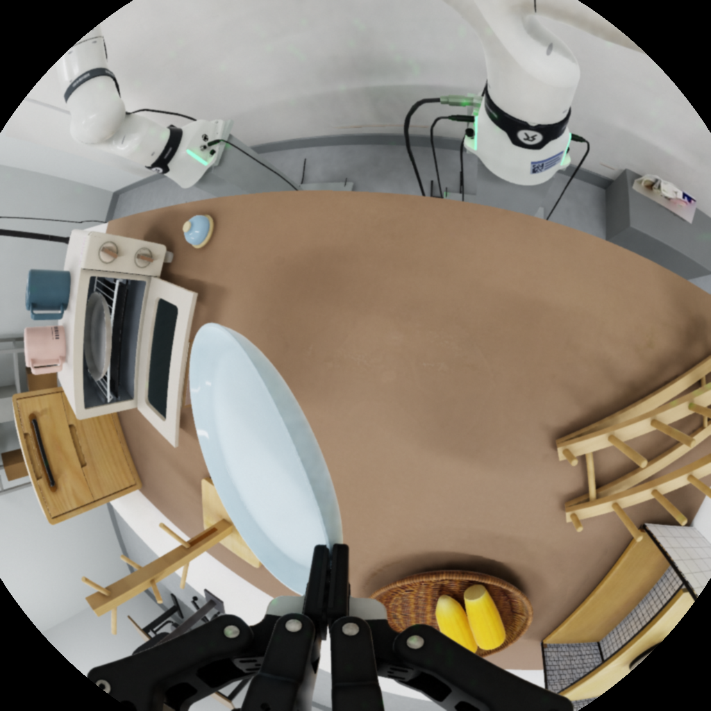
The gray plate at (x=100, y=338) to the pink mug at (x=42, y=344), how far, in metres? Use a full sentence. The gray plate at (x=100, y=338) and the pink mug at (x=42, y=344) sit about 0.136 meters from each other.
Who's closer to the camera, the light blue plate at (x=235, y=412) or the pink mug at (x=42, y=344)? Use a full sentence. The light blue plate at (x=235, y=412) and the pink mug at (x=42, y=344) differ in depth, and the closer of them is the light blue plate.
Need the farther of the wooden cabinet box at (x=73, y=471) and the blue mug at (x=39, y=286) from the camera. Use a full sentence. Between the blue mug at (x=39, y=286) and the wooden cabinet box at (x=73, y=471), the one that lies farther from the camera is the wooden cabinet box.
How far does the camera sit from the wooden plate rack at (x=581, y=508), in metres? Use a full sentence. The depth of the wooden plate rack at (x=581, y=508) is 0.243 meters.
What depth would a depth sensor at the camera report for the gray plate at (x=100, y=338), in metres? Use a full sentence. Seen from the camera, the gray plate at (x=100, y=338) lies at a depth of 0.436 meters.
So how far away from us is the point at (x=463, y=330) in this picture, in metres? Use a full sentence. The distance from the camera to the point at (x=463, y=330) is 0.312 meters.
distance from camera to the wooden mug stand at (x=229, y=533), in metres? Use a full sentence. The wooden mug stand at (x=229, y=533) appears at a camera distance of 0.459 meters.
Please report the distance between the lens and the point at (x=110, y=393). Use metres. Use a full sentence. In this image, the depth of the point at (x=110, y=393) is roughly 0.471 meters.
